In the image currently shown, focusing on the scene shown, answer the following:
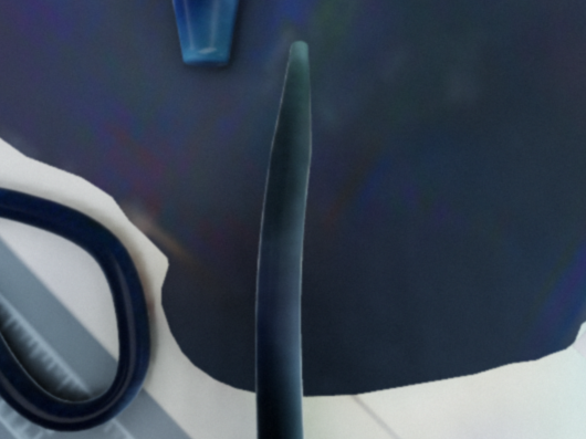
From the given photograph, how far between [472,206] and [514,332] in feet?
0.13

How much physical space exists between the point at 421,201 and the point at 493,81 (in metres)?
0.04

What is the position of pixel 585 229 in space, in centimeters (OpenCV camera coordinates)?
(8.6, 0.3, 16.8)

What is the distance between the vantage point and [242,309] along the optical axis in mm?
170

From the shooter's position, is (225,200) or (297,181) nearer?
(297,181)

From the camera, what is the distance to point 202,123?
0.578 feet

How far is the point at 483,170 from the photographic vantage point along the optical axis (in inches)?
6.77

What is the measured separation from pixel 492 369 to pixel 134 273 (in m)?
0.11

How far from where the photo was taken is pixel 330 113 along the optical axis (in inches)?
6.75

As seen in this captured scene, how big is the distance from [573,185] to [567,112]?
0.02m

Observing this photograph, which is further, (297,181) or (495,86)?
(495,86)

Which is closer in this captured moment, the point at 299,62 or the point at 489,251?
the point at 299,62

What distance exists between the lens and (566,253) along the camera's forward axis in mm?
168

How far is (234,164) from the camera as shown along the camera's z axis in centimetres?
17.5

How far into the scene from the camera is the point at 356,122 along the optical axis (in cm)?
17.1

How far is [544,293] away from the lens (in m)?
0.17

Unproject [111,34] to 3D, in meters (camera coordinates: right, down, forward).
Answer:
(-0.056, -0.057, 0.180)
